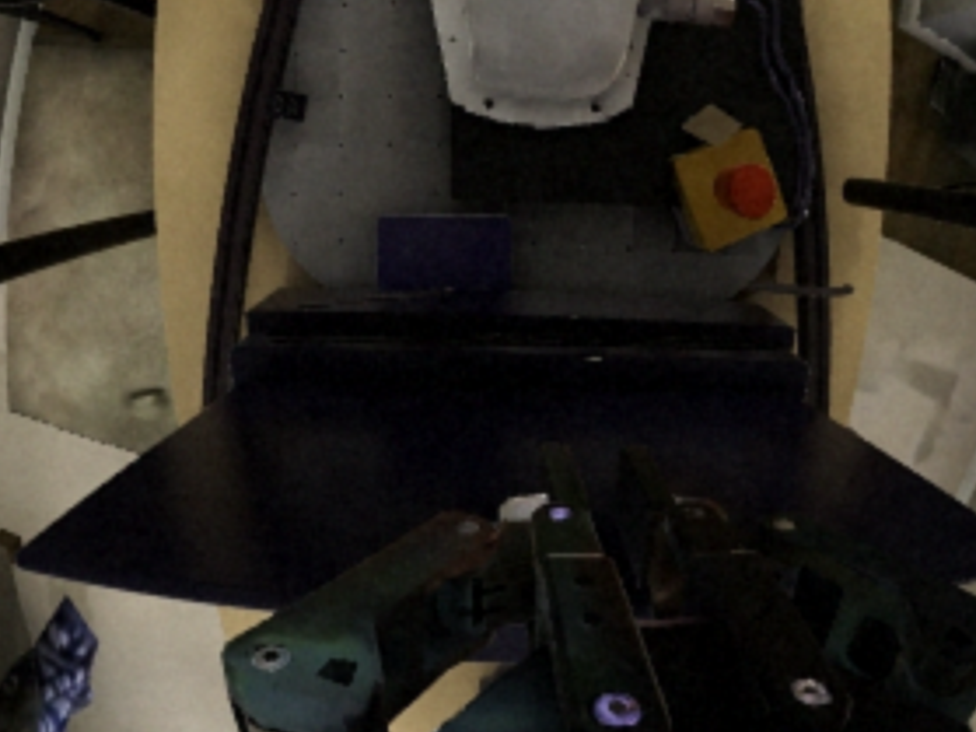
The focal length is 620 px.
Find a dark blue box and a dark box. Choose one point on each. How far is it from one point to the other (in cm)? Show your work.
Dark blue box: at (460, 264), depth ≈ 47.4 cm
Dark box: at (634, 320), depth ≈ 44.3 cm
Gap in the image plane ≈ 13.7 cm
Depth gap = 47.4 - 44.3 = 3.1 cm
Total distance = √(gap in the image plane² + depth gap²) = √(13.7² + 3.1²) = 14.0 cm
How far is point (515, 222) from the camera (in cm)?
49.8
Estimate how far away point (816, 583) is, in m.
0.11
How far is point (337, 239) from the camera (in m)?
0.50
